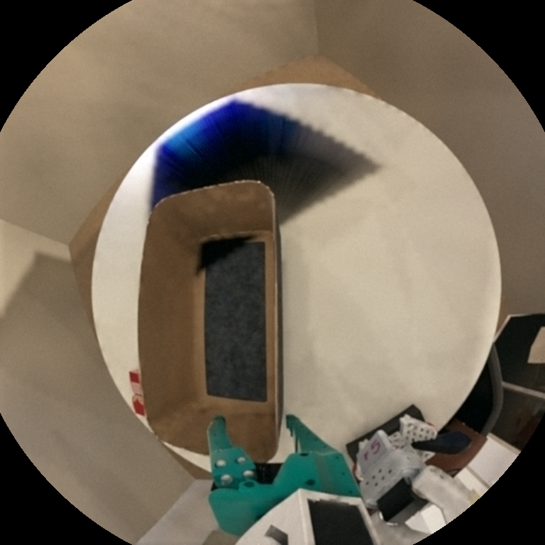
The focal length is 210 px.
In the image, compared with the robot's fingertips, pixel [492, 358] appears higher.
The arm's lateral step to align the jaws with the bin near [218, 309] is 6.3 cm to the left.
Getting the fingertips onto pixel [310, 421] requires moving 4.8 cm to the right, 5.6 cm down and 7.1 cm forward.
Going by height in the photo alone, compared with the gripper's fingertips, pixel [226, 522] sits lower.
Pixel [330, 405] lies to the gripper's right.
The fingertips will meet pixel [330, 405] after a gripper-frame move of 7.1 cm to the right, 3.4 cm down and 6.9 cm forward.
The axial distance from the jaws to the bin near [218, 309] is 10.1 cm.
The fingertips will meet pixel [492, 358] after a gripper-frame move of 36.5 cm to the right, 1.9 cm down and 5.0 cm forward.
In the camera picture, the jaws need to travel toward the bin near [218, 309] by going up.
